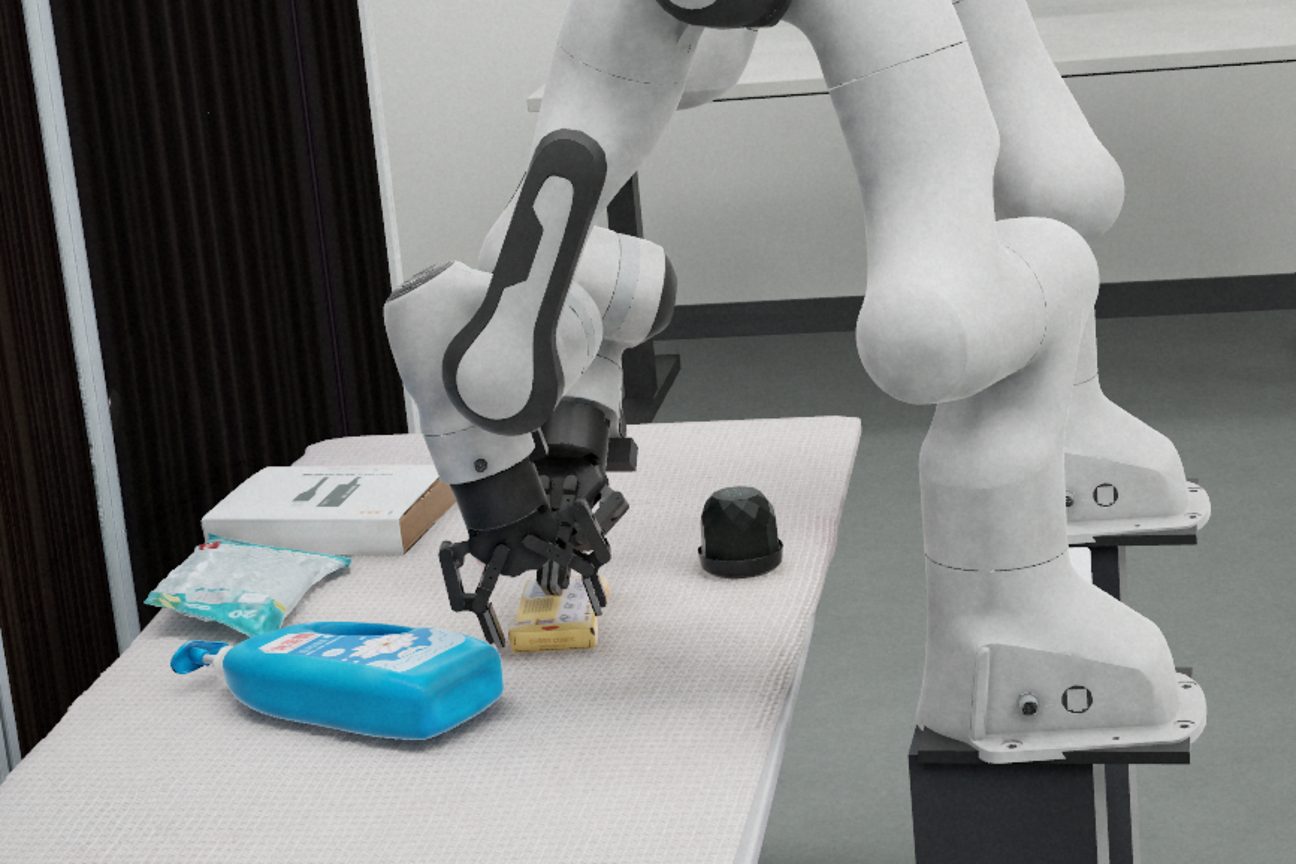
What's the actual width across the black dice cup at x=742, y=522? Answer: 0.2 feet
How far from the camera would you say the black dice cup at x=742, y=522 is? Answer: 8.1 feet
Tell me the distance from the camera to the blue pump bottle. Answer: 7.2 feet
